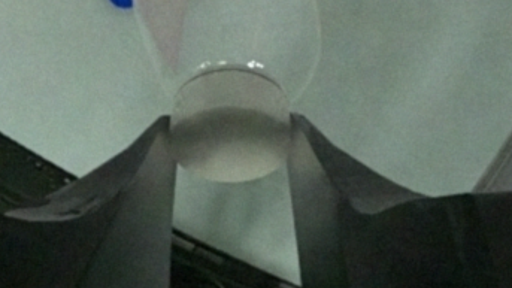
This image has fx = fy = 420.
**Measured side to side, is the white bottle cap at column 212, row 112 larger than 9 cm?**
No.

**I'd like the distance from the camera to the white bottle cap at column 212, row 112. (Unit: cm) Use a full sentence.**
Along the camera's viewing axis, the white bottle cap at column 212, row 112 is 12.8 cm out.

